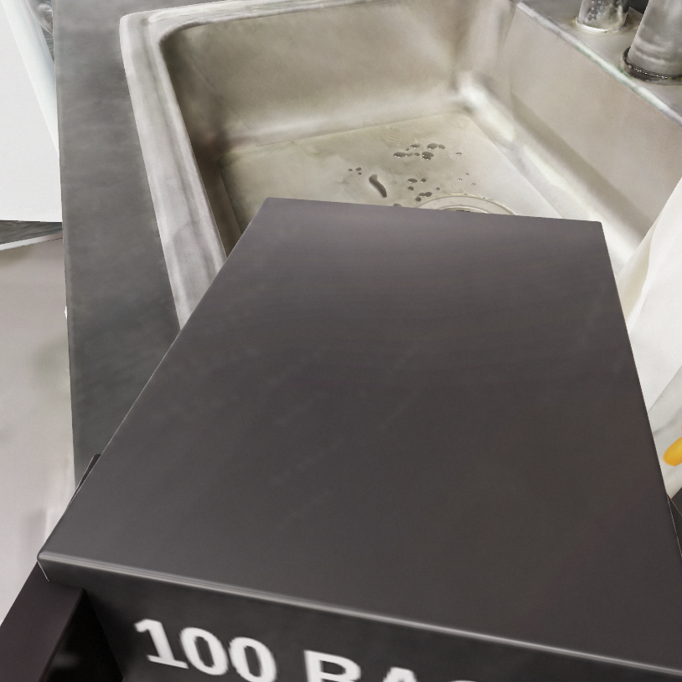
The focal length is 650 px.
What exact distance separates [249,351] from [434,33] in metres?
0.712

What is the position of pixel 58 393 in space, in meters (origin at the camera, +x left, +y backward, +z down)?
(0.609, -1.408, 0.112)

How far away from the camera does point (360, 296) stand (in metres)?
0.107

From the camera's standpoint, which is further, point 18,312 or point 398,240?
point 18,312

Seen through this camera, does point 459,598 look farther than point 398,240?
No

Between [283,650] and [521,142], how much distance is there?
699 mm

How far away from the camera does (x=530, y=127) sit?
2.238ft

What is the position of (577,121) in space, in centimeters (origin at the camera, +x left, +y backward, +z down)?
(-22.5, -60.6, -20.9)

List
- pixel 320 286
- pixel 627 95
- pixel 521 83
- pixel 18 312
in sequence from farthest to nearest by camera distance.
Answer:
pixel 18 312 > pixel 521 83 > pixel 627 95 > pixel 320 286

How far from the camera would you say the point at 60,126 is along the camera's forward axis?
49.1 centimetres

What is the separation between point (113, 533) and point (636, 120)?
1.881 feet

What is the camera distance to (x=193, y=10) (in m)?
0.634

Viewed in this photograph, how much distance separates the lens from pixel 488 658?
0.213ft

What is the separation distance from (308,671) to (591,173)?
61.5cm

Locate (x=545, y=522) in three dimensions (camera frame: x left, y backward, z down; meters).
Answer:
(-0.023, -0.073, 0.020)

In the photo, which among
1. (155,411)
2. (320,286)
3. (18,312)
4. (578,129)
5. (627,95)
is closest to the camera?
(155,411)

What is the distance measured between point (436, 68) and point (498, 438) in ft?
2.428

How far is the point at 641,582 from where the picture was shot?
0.067m

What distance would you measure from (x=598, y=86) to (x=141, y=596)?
0.611m

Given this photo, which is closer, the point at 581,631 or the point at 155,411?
the point at 581,631

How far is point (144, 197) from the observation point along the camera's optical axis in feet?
1.409

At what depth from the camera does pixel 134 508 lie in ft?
0.248

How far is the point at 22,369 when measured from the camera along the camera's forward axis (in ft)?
4.764
